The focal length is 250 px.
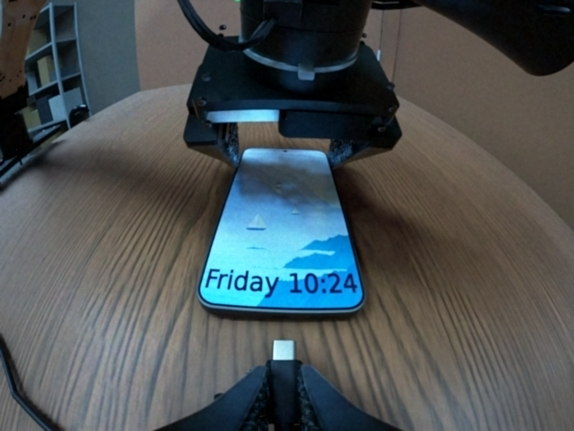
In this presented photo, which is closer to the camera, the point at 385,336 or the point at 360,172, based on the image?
the point at 385,336

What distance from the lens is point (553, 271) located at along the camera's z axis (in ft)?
0.361

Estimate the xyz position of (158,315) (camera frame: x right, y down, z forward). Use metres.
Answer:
(-0.060, 0.046, 0.098)

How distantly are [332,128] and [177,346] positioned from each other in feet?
0.409

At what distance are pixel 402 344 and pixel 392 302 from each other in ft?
0.075

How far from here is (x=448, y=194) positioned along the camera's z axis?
0.186 meters

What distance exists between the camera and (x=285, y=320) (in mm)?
101

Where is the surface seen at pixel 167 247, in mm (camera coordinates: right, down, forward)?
(-70, 19, 133)

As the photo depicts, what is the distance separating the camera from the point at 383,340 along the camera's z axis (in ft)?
0.302

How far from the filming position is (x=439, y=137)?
12.36 inches

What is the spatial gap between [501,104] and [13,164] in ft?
2.487

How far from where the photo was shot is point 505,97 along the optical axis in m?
0.240

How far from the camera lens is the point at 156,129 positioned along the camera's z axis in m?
0.307

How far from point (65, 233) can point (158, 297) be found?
0.375 ft

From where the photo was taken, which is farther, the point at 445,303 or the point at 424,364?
the point at 445,303

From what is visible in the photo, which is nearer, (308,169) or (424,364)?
(424,364)

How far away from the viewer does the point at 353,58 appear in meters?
0.094
